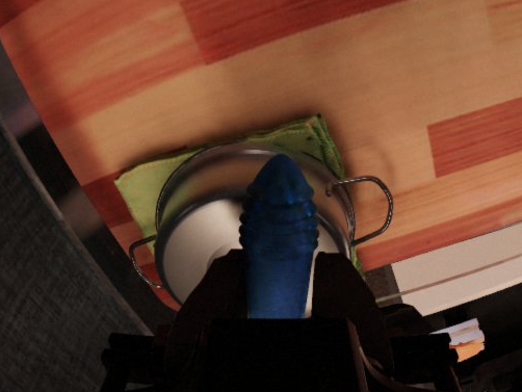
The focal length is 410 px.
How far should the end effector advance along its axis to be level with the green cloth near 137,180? About 5.1 cm.
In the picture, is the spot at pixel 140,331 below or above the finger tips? In the picture, the spot at pixel 140,331 is below the finger tips.
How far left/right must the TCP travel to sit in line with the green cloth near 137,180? I'd say 6.6 cm to the left.
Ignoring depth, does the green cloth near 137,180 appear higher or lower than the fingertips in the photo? In the photo, the green cloth near 137,180 appears higher than the fingertips.
